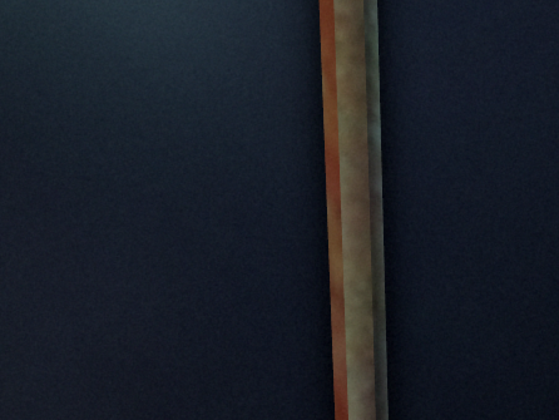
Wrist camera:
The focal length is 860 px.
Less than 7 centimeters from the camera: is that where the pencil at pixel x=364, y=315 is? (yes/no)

no

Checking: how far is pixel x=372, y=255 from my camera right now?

roughly 12.4 centimeters

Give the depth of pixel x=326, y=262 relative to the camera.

roughly 13.1 centimeters

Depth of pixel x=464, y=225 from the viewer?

roughly 12.9 centimeters

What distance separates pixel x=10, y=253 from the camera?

roughly 13.3 centimeters

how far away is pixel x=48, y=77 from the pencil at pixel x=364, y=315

roughly 5.6 centimeters

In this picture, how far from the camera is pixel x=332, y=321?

roughly 12.8 centimeters

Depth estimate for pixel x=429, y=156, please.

roughly 12.7 centimeters

